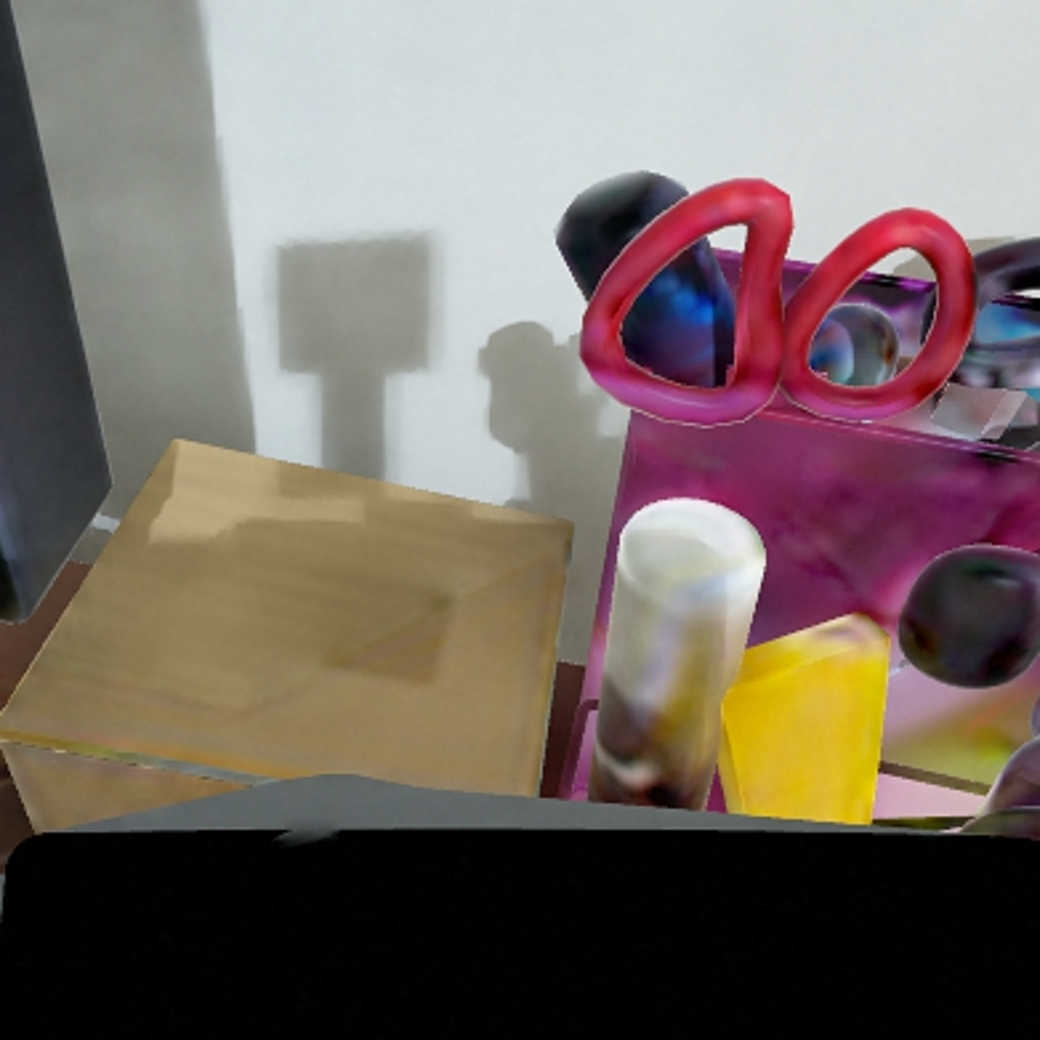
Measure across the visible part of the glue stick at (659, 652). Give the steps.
Physical size: about 1.9 cm
Edge pixels: (606, 645), (741, 664)
Size in the image = sqrt((741 - 606)^2 + (664 - 645)^2) = 136 px
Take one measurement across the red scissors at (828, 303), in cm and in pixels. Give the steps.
Physical size: about 4.9 cm
Edge pixels: (590, 303), (978, 303)
Size in the image = 978 - 590 = 388 px
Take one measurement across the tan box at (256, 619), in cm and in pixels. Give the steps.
Physical size: about 8.4 cm
Edge pixels: (80, 587), (555, 675)
Size in the image = sqrt((555 - 80)^2 + (675 - 587)^2) = 483 px
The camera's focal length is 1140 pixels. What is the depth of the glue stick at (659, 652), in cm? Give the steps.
Distance = focal length * physical size / size in the image = 1140 * 1.9 / 136 = 15.9 cm
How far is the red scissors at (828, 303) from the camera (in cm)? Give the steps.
Distance = focal length * physical size / size in the image = 1140 * 4.9 / 388 = 14.4 cm
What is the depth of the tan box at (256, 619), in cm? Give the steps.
Distance = focal length * physical size / size in the image = 1140 * 8.4 / 483 = 19.8 cm
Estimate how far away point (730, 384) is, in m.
0.16
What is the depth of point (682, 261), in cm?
15.9
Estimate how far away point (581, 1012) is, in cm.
3.3
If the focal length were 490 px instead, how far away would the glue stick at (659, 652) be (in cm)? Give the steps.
Distance = focal length * physical size / size in the image = 490 * 1.9 / 136 = 6.8 cm
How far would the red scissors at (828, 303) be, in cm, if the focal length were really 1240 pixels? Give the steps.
Distance = focal length * physical size / size in the image = 1240 * 4.9 / 388 = 15.7 cm
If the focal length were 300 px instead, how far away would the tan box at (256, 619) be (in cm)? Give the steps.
Distance = focal length * physical size / size in the image = 300 * 8.4 / 483 = 5.2 cm
